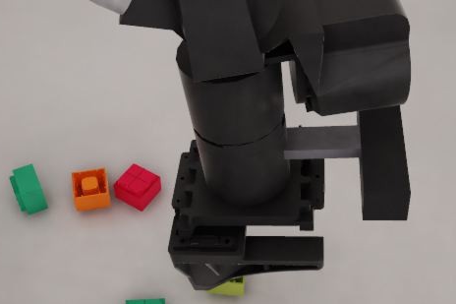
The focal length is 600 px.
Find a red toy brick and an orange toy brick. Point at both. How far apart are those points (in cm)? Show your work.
Red toy brick: pixel (134, 191), depth: about 55.4 cm
Orange toy brick: pixel (96, 190), depth: about 56.0 cm
Difference across the image: about 3.5 cm
Depth difference = 56.0 - 55.4 = 0.6 cm
Distance = sqrt(difference across the image^2 + depth difference^2) = sqrt(3.5^2 + 0.6^2) = 3.6 cm
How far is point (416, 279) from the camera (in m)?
0.516
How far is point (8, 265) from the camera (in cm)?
53.3
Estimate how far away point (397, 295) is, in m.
0.507
